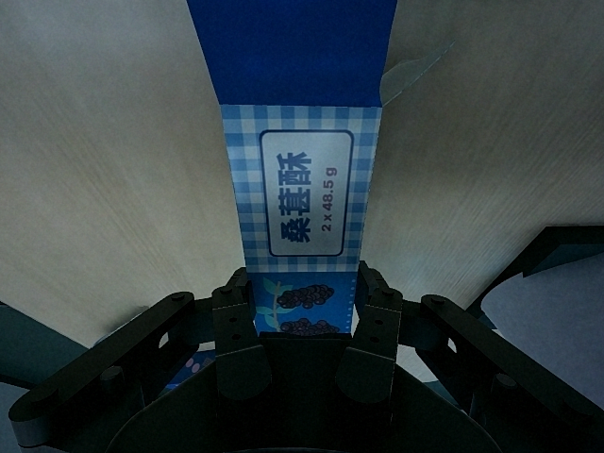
Which is more close to camera, the surface at (103, 158) or the surface at (66, 415)? Format: JSON
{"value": "surface at (66, 415)"}

Estimate depth: the surface at (302, 439). (Unit: cm) Format: JSON
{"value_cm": 5.4}

Check whether the distance from the camera to the surface at (217, 337) is below 3.2 cm. Format: JSON
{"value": false}

Report the depth value at the surface at (343, 226). (Unit: cm) Format: JSON
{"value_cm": 11.0}

